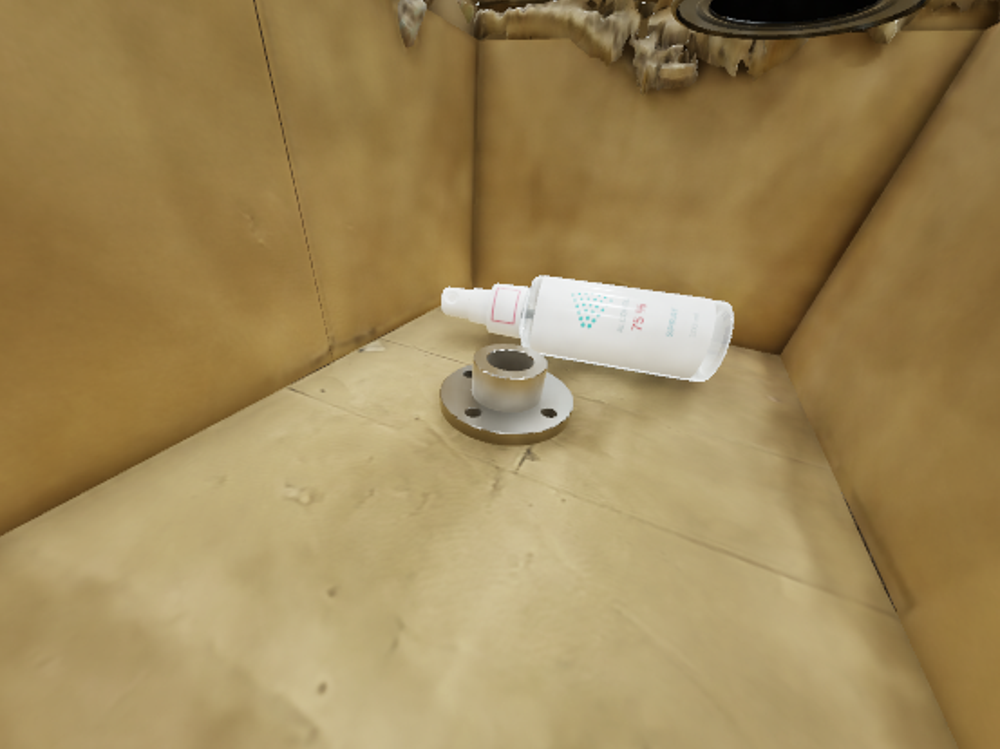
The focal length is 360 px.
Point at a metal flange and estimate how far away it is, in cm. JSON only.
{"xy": [512, 413], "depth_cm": 14.3}
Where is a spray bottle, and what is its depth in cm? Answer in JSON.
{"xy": [671, 321], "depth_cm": 16.5}
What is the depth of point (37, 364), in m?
0.090
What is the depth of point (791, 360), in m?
0.205
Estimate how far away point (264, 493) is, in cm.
11.0
